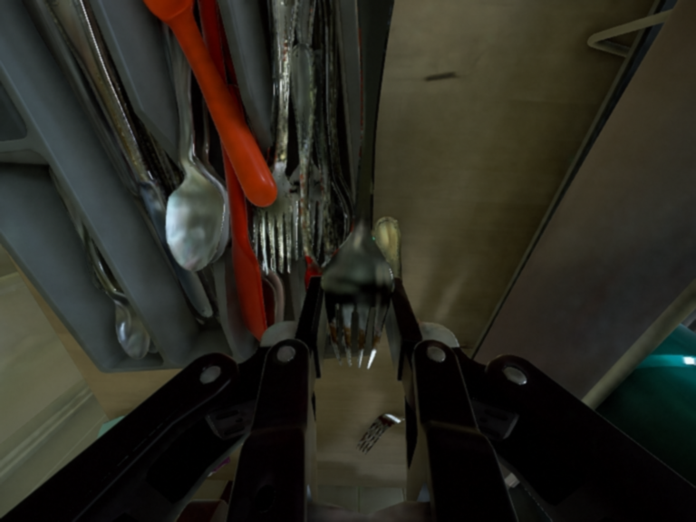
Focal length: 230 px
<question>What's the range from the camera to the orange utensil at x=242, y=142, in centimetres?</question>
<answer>14.0 cm</answer>
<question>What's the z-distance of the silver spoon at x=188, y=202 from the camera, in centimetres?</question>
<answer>16.6 cm</answer>
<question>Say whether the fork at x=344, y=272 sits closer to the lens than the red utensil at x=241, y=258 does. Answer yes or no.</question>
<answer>yes</answer>
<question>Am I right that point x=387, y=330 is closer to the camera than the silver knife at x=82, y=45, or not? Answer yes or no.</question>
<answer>yes</answer>
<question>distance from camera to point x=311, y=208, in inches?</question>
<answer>6.9 in</answer>
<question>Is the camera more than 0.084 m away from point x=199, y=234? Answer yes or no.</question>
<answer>yes</answer>
